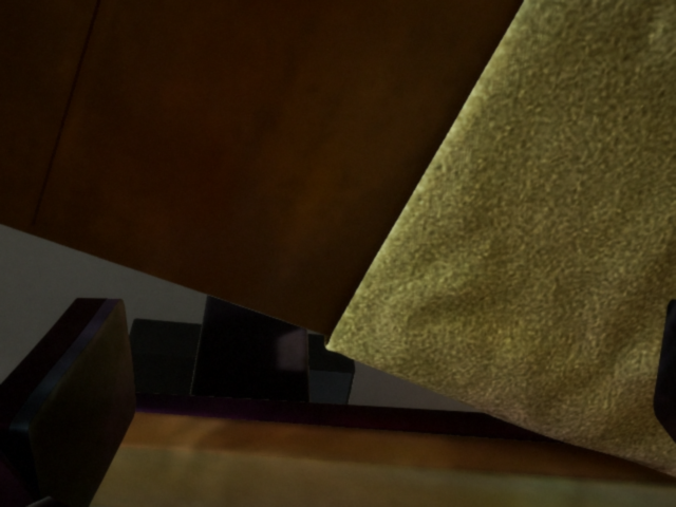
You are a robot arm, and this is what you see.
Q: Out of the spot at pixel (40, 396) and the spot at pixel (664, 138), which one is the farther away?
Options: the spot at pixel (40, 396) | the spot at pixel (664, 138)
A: the spot at pixel (664, 138)
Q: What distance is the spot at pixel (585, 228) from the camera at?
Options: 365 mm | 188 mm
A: 365 mm
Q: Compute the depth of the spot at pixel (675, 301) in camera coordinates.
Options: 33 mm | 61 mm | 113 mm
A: 113 mm
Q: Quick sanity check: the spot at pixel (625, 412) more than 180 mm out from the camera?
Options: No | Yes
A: Yes
